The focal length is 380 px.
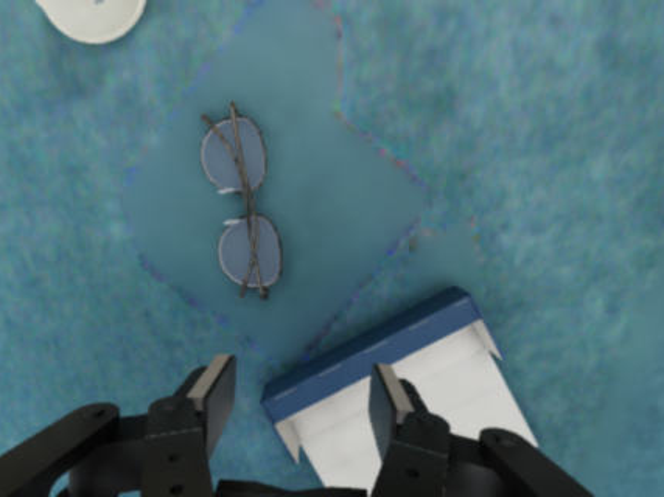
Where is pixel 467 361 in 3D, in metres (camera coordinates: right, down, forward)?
(0.095, 0.080, 0.275)

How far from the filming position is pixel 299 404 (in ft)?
0.81

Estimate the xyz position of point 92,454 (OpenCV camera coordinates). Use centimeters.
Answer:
(-5.9, 5.1, 9.0)

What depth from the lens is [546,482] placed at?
8.4 centimetres

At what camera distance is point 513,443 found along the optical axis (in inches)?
3.80

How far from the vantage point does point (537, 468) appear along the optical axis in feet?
0.29

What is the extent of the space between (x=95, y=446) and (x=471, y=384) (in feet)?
0.82

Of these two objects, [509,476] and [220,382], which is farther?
[220,382]

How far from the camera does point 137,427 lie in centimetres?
9.8

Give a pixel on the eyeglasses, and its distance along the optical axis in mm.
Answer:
(234,171), 258 mm

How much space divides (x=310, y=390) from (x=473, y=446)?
6.12 inches

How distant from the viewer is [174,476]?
0.224 ft

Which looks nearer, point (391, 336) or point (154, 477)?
point (154, 477)

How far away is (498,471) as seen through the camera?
9.2cm

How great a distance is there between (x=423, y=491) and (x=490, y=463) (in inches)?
1.31

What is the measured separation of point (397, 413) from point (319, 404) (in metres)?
0.18

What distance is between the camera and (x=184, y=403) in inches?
4.05

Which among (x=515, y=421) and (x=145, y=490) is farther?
(x=515, y=421)
